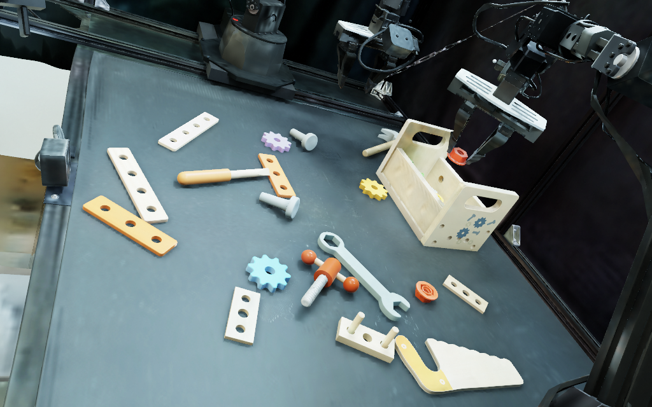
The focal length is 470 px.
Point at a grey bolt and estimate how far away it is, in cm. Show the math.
Pixel: (282, 204)
Opposite edges: (261, 192), (297, 210)
Size in the image = sqrt((297 - 261)^2 + (210 - 192)^2) = 40 px
Physical size: about 5.9 cm
Distance from the camera = focal length * physical size / size in the image = 470 * 5.9 / 40 = 69.3 cm
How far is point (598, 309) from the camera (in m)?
0.736
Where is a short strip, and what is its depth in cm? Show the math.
Pixel: (353, 337)
Opposite edges: (338, 322), (394, 345)
Size in the image = sqrt((394 - 338)^2 + (345 - 322)^2) = 61 px
Physical size: about 7.2 cm
Distance from the camera = focal length * physical size / size in the image = 470 * 7.2 / 61 = 55.5 cm
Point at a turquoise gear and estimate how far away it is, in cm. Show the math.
Pixel: (257, 269)
Opposite edges: (249, 263), (287, 283)
Size in the image = sqrt((287 - 249)^2 + (283 - 263)^2) = 43 px
Physical size: about 5.2 cm
Distance from the camera = focal length * physical size / size in the image = 470 * 5.2 / 43 = 56.8 cm
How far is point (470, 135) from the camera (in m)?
1.024
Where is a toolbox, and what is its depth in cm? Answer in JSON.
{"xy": [456, 221], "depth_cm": 76.3}
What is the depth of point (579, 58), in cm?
53.9
